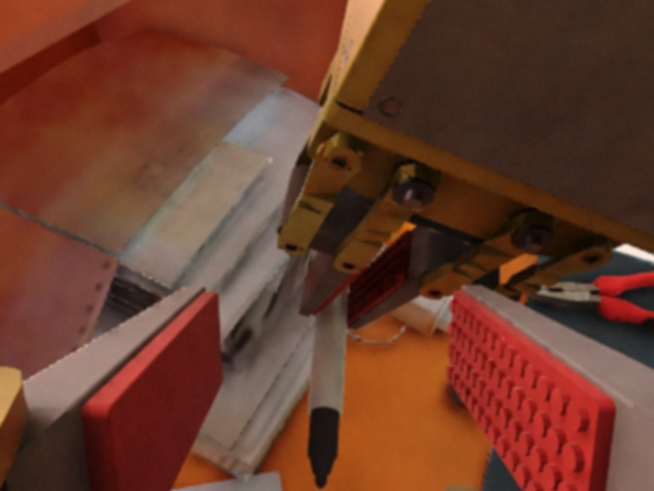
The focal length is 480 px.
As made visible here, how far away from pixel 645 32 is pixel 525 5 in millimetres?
18

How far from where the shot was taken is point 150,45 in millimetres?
420

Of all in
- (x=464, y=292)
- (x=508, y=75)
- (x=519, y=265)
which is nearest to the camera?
(x=508, y=75)

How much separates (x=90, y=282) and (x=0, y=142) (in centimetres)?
13.2

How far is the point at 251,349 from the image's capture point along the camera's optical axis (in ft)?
1.066

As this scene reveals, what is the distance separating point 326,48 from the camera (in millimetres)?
403

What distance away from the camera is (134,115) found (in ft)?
1.100

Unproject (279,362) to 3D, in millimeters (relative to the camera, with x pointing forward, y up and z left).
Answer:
(332, -84, 33)

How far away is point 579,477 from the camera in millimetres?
53

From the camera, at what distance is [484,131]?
0.303 feet

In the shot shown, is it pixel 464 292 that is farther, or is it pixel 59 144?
pixel 59 144

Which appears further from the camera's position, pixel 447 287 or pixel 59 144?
pixel 59 144

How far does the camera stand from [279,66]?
433mm

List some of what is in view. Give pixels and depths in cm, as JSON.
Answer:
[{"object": "red handled pliers", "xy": [555, 297], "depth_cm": 37.7}, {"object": "marker", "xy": [326, 443], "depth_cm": 16.4}]

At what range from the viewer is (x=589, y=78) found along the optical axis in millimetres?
79

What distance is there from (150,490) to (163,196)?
9.78 inches

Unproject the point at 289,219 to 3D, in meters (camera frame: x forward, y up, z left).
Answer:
(0.136, 0.007, 0.011)

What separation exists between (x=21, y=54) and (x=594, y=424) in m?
0.171
